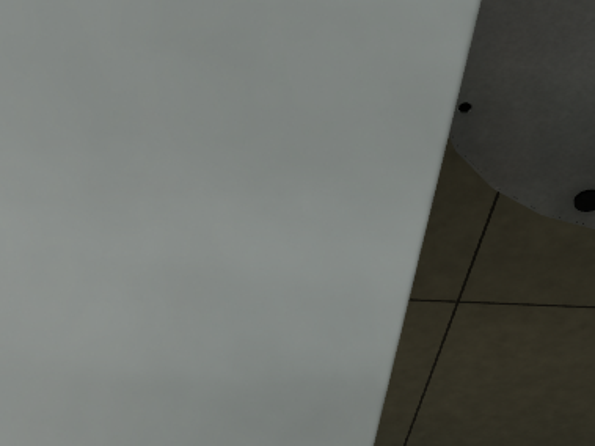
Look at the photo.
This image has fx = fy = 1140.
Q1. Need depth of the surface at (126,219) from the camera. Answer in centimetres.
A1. I'd say 25.0 centimetres.

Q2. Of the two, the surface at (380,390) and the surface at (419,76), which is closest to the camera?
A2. The closer one is the surface at (419,76).

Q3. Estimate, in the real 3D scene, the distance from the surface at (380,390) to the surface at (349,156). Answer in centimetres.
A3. It comes to 9.1 centimetres.

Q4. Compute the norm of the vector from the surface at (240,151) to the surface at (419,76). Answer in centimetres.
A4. I'd say 4.1 centimetres.

